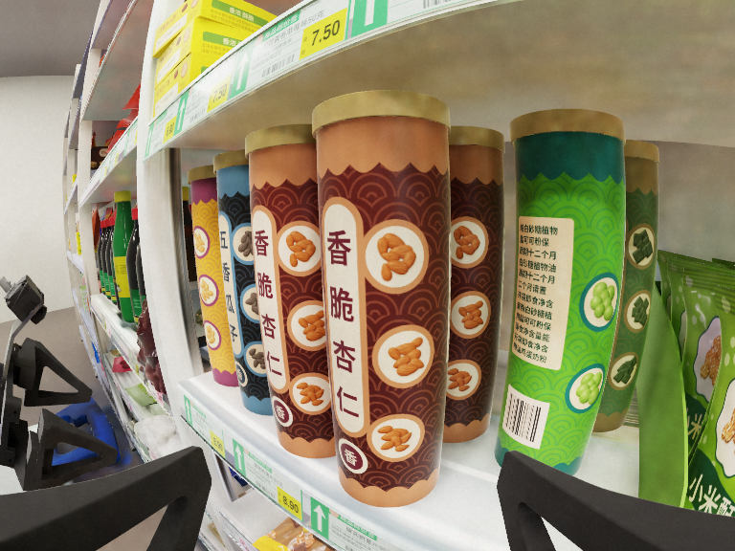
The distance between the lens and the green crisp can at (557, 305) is 15.8 centimetres.
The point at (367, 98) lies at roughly 13.2 centimetres from the camera.
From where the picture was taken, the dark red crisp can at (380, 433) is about 16.2 centimetres away.
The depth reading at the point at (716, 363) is 12.2 centimetres.
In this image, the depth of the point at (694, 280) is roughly 14.6 centimetres.
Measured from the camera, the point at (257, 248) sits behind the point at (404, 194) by 6.2 centimetres.
